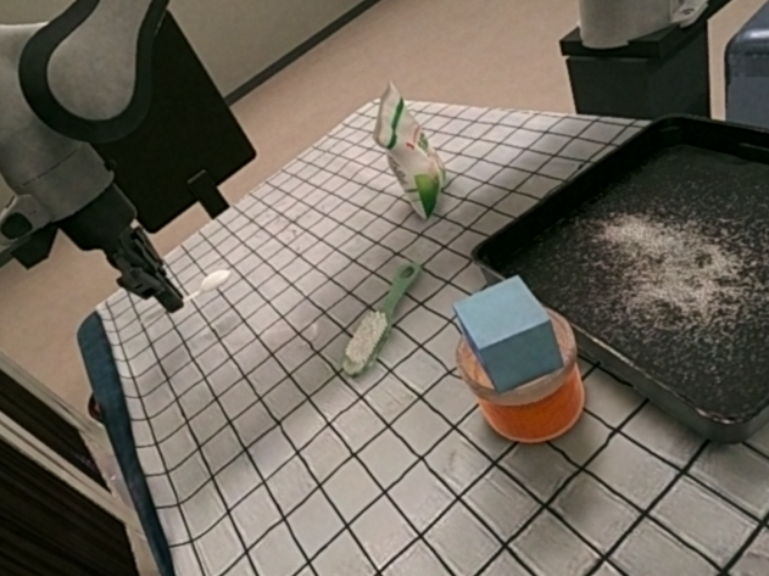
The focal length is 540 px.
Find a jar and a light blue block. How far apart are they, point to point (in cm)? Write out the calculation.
Jar: at (569, 403), depth ≈ 38.5 cm
Light blue block: at (503, 326), depth ≈ 34.3 cm
Gap in the image plane ≈ 8.3 cm
Depth gap = 38.5 - 34.3 = 4.2 cm
Distance = √(gap in the image plane² + depth gap²) = √(8.3² + 4.2²) = 9.3 cm
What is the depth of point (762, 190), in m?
0.49
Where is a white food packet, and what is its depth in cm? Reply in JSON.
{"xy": [401, 146], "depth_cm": 62.2}
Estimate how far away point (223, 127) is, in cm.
152.0
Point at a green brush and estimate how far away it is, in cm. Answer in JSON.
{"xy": [373, 335], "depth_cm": 54.1}
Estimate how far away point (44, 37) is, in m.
0.42
